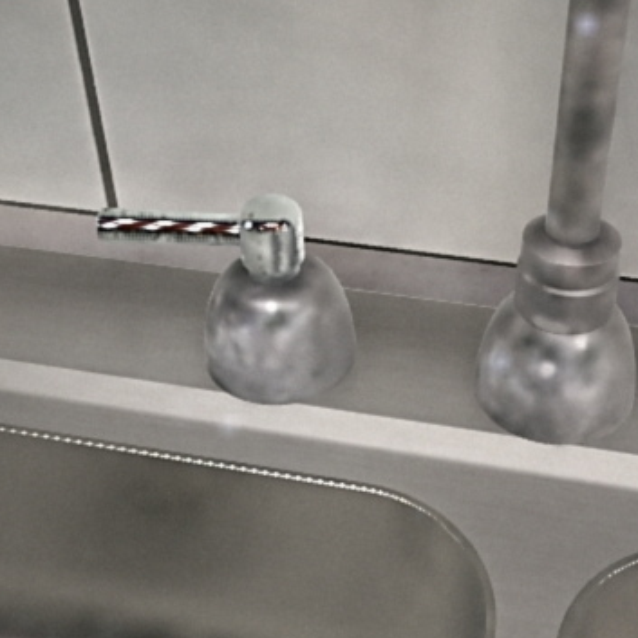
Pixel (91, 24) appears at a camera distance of 41.5 centimetres.
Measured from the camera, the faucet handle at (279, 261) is 34.8 centimetres away.
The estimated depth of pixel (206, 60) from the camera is 41.0 centimetres.
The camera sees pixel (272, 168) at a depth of 43.4 centimetres.
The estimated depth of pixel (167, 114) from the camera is 43.1 centimetres.
